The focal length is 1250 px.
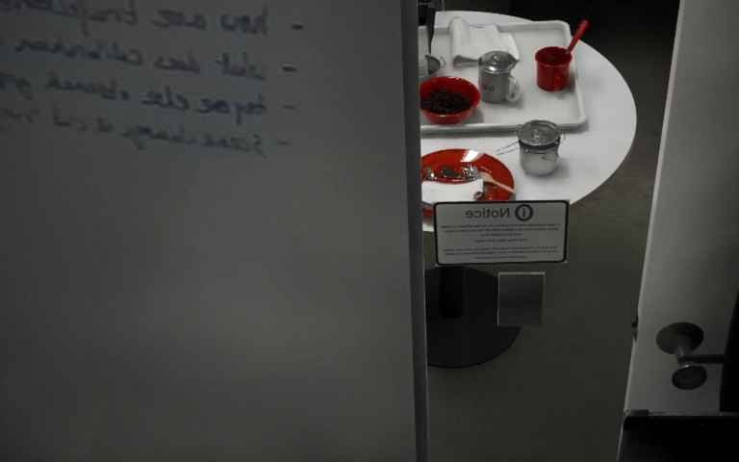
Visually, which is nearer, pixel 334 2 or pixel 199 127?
pixel 334 2

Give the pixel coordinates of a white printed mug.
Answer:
(497, 94)

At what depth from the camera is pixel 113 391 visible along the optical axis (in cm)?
216.5

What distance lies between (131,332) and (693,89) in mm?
973

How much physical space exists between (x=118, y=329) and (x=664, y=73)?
286.3 centimetres

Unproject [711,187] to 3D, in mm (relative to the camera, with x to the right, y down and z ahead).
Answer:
(523, -67, 1912)

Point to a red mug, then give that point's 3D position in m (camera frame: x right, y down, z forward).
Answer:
(552,69), at (0.450, -0.395, 3.066)

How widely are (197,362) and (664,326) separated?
792mm

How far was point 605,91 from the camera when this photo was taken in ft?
10.222

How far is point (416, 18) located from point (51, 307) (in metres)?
0.810

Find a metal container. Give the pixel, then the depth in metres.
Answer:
(543,163), 2.861 metres

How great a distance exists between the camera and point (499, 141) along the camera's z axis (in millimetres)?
2990

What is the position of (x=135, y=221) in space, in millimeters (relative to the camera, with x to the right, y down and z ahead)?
(-356, -14, 1897)

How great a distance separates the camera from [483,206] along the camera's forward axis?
1832mm

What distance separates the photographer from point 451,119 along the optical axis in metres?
2.998

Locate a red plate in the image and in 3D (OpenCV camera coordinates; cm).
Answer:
(489, 166), at (27.8, -15.0, 289.5)

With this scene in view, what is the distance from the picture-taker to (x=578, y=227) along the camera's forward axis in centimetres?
383.9

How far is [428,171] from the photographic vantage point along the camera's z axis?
2.900 metres

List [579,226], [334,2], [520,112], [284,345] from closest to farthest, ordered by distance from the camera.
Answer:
[334,2], [284,345], [520,112], [579,226]

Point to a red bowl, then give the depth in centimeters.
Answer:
[471, 93], 306.4 centimeters

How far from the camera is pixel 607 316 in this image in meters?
3.554

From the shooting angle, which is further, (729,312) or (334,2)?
(729,312)
